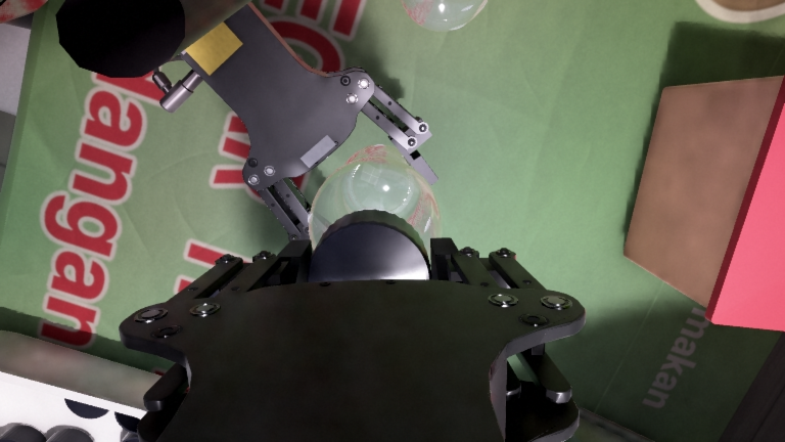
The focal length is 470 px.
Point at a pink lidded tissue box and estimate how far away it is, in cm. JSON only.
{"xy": [720, 151], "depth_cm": 28.8}
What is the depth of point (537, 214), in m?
0.378
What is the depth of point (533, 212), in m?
0.378
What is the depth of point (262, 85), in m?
0.242
